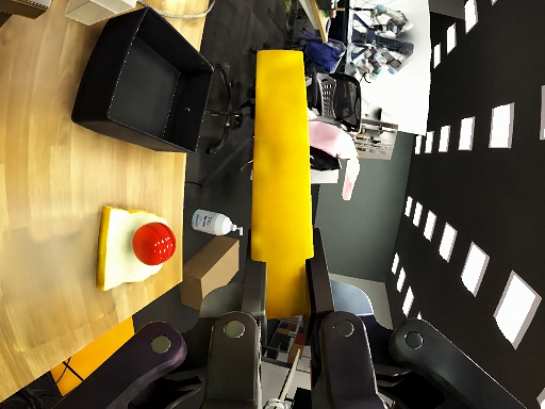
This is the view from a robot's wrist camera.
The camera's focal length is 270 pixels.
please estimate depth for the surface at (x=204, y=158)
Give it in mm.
The surface at (x=204, y=158) sits about 1856mm away.
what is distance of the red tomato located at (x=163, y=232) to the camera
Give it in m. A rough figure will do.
0.33m.
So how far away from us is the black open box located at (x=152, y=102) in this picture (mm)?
Estimated at 336mm.
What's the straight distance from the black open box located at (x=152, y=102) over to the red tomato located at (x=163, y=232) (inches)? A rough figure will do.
approx 7in
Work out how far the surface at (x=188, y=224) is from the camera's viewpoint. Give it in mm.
About 1799mm.
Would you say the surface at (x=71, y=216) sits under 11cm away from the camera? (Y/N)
N
